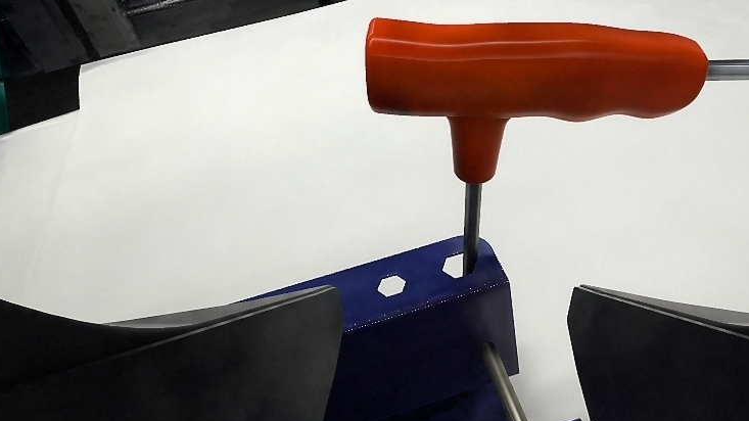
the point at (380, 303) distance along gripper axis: 1 inch.
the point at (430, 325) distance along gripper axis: 1 inch.
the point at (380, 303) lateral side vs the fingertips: Left.
